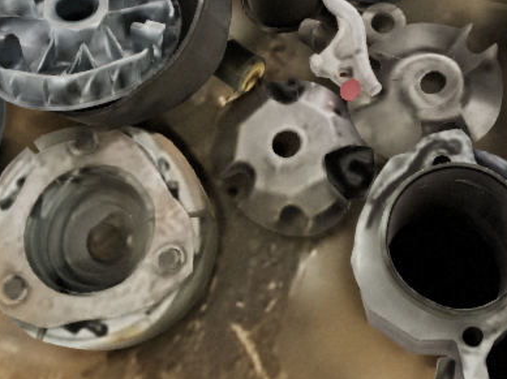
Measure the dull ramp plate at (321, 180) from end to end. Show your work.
Real size ~ 9.2 cm
Edge pixels: (249, 88), (336, 223)
Size in pixels = sqrt((336 - 249)**2 + (223 - 88)**2) = 161 px
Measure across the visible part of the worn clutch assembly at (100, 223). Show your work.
Real size ~ 11.7 cm
Edge pixels: (88, 350), (110, 125)
Size in pixels = sqrt((110 - 88)**2 + (350 - 125)**2) = 226 px
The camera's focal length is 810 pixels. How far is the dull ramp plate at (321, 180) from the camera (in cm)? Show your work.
Distance from the camera = focal length * real size / size in pixels = 810 * 9.2 / 161 = 46.3 cm
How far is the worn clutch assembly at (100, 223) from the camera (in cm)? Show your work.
Distance from the camera = focal length * real size / size in pixels = 810 * 11.7 / 226 = 41.9 cm
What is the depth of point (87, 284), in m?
0.430
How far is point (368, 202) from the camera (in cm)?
35.9
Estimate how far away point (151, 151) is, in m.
0.428
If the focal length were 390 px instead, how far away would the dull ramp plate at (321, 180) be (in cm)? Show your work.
Distance from the camera = focal length * real size / size in pixels = 390 * 9.2 / 161 = 22.3 cm
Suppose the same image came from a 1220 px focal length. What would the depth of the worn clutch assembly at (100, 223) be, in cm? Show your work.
Distance from the camera = focal length * real size / size in pixels = 1220 * 11.7 / 226 = 63.2 cm
